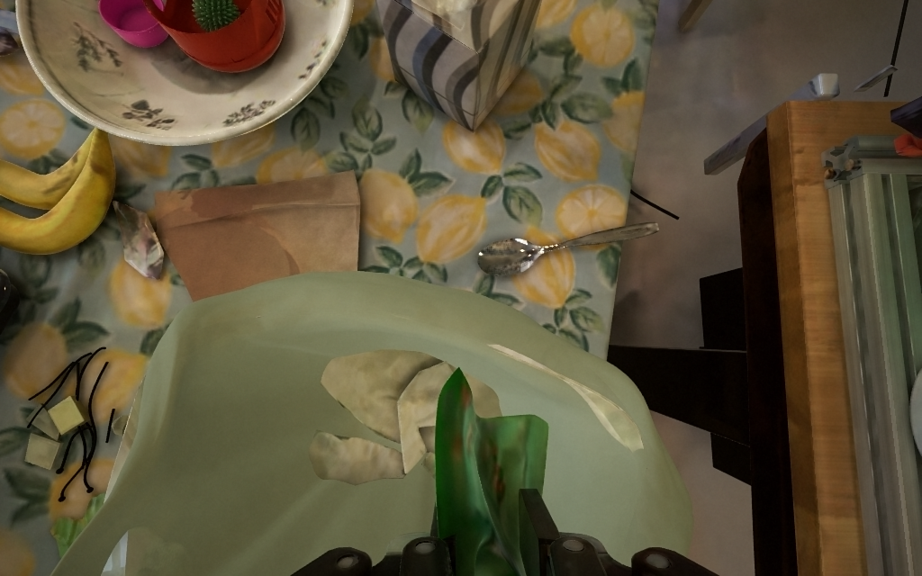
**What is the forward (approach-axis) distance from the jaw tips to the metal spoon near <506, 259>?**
Around 28.9cm to go.

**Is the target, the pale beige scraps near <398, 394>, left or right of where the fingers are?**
Hmm, left.

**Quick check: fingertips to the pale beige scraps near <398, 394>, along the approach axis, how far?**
22.6cm along the approach axis.

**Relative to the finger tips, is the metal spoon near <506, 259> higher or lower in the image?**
In the image, the metal spoon near <506, 259> appears higher than the finger tips.

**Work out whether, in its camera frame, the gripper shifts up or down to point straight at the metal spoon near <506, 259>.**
Up, toward the metal spoon near <506, 259>.

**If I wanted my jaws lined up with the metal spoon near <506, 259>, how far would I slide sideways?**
From here, 4.0cm to the right.

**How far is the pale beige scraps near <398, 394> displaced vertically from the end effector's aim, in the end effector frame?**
Should be 0.2cm up.

